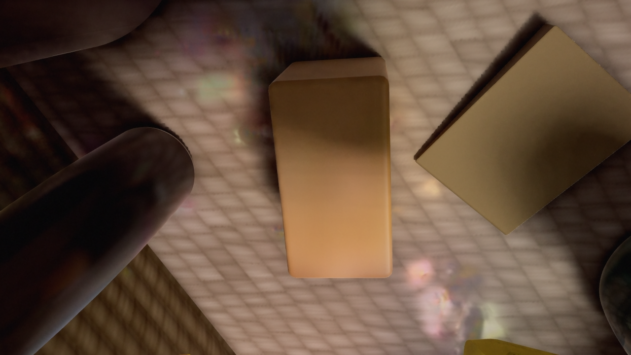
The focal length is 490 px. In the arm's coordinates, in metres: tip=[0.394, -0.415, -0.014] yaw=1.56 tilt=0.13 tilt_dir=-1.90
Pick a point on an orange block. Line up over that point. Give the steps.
Orange block: at (344, 233)
Spot straight below the gripper: (346, 221)
Gap right in the image ≈ -0.001 m
Gap up in the image ≈ -0.004 m
Image right, in the arm's axes = (cos(yaw), sin(yaw)) = (cos(1.56), sin(1.56)) = (0.011, 1.000)
Image up, in the arm's axes = (-sin(yaw), cos(yaw)) = (-1.000, 0.011)
Move = gap right × image right + gap up × image up = -0.001 × (0.011, 1.000) + (-0.004) × (-1.000, 0.011) = (0.004, -0.001) m
Target = tip + move = (0.394, -0.415) + (0.004, -0.001) = (0.398, -0.416) m
Length of the move = √(0.004² + (-0.001)²) = 0.004 m
Lined up before the move (within 0.02 m)? 0.004 < 0.02, so yes
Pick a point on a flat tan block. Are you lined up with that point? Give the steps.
Flat tan block: at (528, 124)
Spot straight below the gripper: (346, 221)
Gap right in the image ≈ 0.062 m
Gap up in the image ≈ 0.021 m
Image right, in the arm's axes = (cos(yaw), sin(yaw)) = (cos(1.56), sin(1.56)) = (0.011, 1.000)
Image up, in the arm's axes = (-sin(yaw), cos(yaw)) = (-1.000, 0.011)
Move = gap right × image right + gap up × image up = 0.062 × (0.011, 1.000) + 0.021 × (-1.000, 0.011) = (-0.020, 0.062) m
Target = tip + move = (0.394, -0.415) + (-0.020, 0.062) = (0.374, -0.353) m
Length of the move = √((-0.020)² + 0.062²) = 0.065 m
Lined up (within 0.02 m)? 0.065 ≥ 0.02, so no
